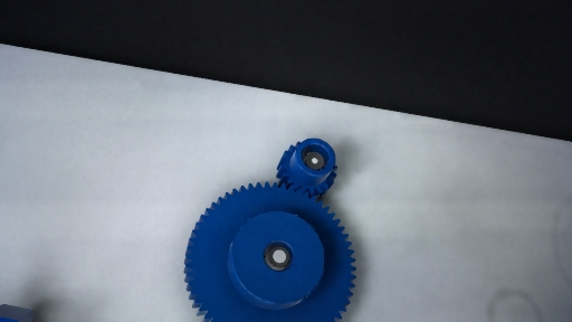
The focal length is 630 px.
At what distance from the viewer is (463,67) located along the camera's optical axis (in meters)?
0.30

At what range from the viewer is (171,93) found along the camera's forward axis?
25.7cm

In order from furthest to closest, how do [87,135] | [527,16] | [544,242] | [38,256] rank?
1. [527,16]
2. [544,242]
3. [87,135]
4. [38,256]

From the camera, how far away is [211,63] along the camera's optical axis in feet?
0.90

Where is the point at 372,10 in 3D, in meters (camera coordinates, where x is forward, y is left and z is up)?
(0.304, -0.042, 0.072)

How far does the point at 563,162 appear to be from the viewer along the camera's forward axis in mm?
284

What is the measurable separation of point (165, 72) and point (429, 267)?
135 millimetres

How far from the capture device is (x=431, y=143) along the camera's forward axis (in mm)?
273

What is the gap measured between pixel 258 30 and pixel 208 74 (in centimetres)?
3.3

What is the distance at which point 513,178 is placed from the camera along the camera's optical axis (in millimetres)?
275

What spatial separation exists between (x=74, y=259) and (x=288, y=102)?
0.11 meters

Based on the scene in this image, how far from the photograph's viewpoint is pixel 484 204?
267 millimetres

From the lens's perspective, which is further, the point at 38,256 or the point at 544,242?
the point at 544,242

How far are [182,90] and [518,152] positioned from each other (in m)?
0.15

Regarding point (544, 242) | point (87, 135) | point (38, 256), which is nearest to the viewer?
point (38, 256)

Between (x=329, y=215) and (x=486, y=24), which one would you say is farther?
(x=486, y=24)

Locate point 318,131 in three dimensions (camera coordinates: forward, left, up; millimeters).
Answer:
(264, -14, 12)

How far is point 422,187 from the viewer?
26.4cm

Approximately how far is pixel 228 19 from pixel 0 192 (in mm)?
122

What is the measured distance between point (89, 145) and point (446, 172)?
0.15 metres

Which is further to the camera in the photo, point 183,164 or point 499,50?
point 499,50

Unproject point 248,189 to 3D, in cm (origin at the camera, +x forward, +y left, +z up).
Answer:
(23.7, 1.4, -1.1)

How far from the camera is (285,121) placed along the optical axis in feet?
0.86
